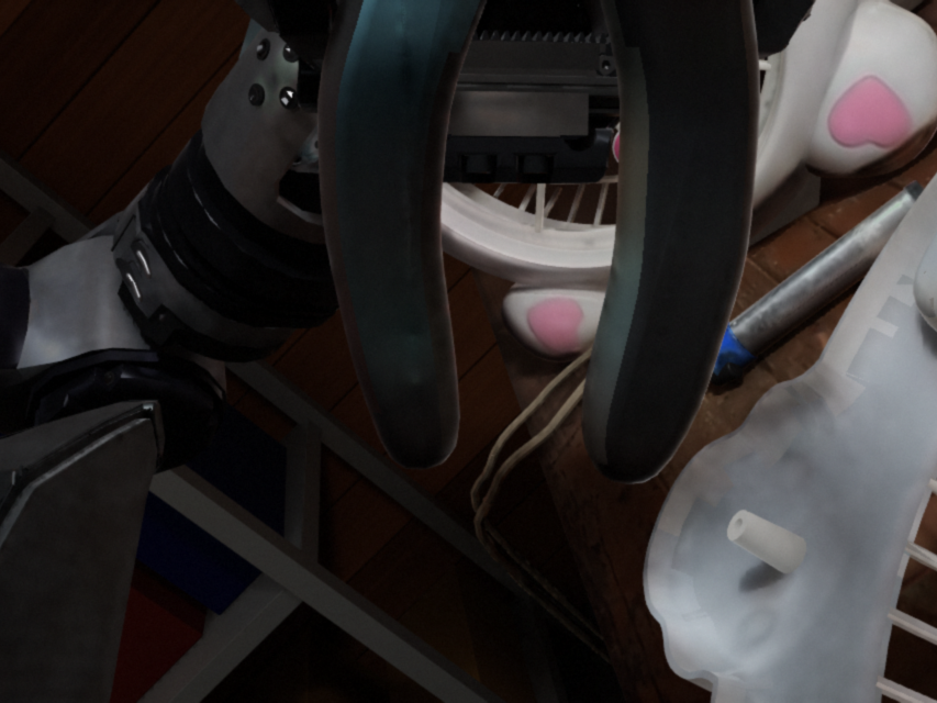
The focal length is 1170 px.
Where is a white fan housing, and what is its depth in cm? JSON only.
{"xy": [813, 489], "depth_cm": 26.3}
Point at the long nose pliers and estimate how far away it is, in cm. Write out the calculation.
Position in the image: (660, 311)
Endpoints: (615, 238), (747, 244)
Span in pixels = √((747 - 615)² + (244 - 238)²) = 132 px
Real span ≈ 1.7 cm
Distance from the camera = focal length · real span / span in pixels = 1170 · 1.7 / 132 = 15.1 cm
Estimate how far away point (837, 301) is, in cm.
45.7
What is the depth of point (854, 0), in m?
0.455
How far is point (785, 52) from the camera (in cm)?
46.0
